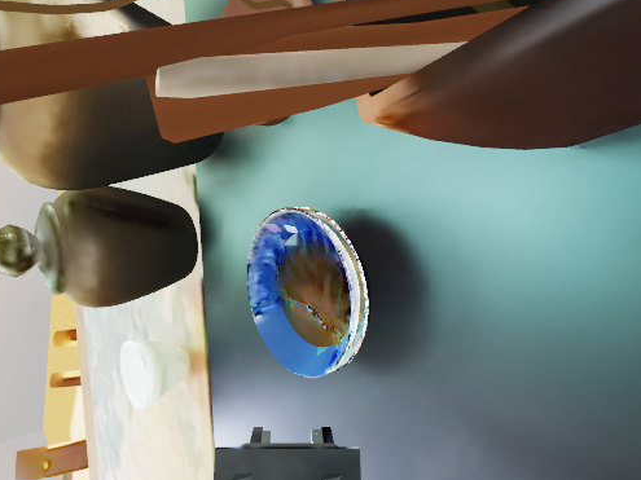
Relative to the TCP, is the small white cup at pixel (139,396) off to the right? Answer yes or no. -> no
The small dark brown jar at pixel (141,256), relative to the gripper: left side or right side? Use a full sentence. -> Relative to the gripper, the small dark brown jar at pixel (141,256) is on the left.
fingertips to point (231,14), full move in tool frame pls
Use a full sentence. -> In the end effector's own frame, reaching point (231,14) takes a move of 3.8 centimetres to the left, 19.6 centimetres up and 13.5 centimetres forward.
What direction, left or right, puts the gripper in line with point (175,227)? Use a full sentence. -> To grasp point (175,227), the jaws have to slide left.
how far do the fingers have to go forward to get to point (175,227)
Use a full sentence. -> Along where the gripper points, the separation between its tips and point (175,227) is 18.2 centimetres.
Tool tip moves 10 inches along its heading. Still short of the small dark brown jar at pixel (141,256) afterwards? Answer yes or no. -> no
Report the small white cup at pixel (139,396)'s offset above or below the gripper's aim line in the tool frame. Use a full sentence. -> The up/down move of the end effector in its own frame that lines it up with the small white cup at pixel (139,396) is 8.5 centimetres down.
